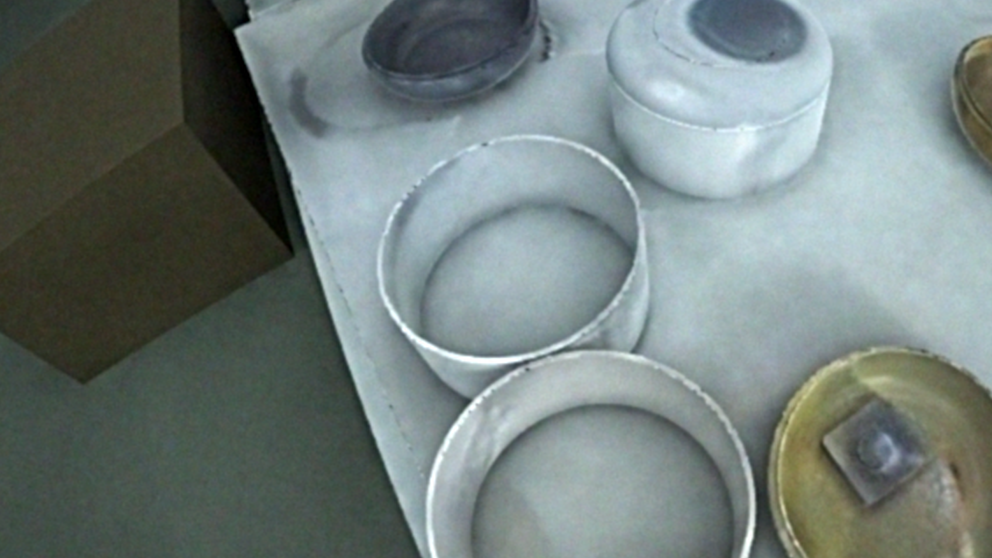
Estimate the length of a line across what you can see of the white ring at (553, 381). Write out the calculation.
Actual size ≈ 14.6 cm
Edge pixels: (426, 511), (754, 511)
Size in pixels = 754 − 426 = 328 px
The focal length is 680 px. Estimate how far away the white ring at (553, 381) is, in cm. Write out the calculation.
Depth = focal length × actual size ÷ size in pixels = 680 × 14.6 ÷ 328 = 30.3 cm
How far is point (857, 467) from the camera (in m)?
0.319
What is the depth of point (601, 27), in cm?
50.3
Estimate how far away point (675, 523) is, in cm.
33.2
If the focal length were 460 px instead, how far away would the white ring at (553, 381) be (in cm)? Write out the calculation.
Depth = focal length × actual size ÷ size in pixels = 460 × 14.6 ÷ 328 = 20.5 cm
